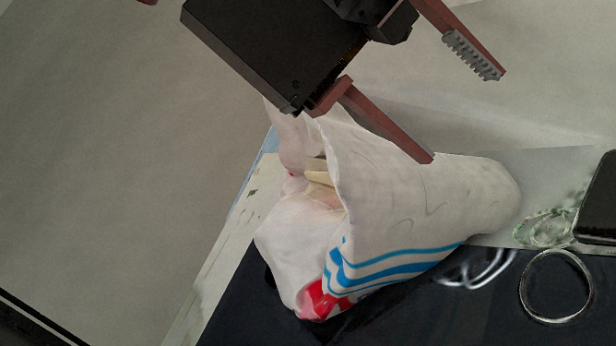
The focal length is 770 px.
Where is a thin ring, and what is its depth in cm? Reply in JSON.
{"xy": [579, 315], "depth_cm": 48.1}
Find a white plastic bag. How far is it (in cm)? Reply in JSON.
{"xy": [385, 220], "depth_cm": 53.8}
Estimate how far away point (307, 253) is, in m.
0.628
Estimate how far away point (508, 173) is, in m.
0.604
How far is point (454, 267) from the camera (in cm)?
57.0
